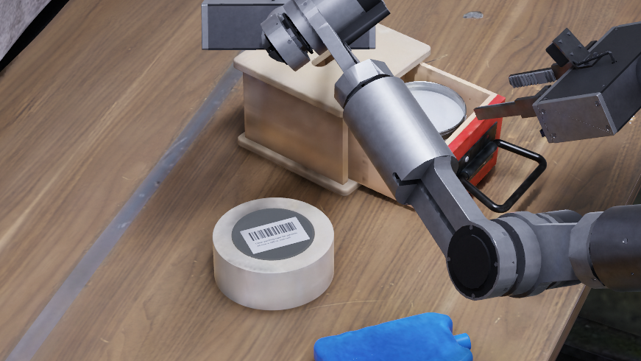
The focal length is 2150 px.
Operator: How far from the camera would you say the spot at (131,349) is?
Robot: Approximately 204 cm
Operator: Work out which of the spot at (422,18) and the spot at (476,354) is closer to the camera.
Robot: The spot at (476,354)
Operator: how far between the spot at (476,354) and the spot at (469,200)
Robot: Approximately 35 cm
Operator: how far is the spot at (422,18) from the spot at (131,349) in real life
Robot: Approximately 64 cm
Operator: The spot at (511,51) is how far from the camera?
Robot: Approximately 244 cm
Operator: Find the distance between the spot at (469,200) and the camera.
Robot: Approximately 172 cm
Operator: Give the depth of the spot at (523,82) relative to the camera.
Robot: Approximately 215 cm
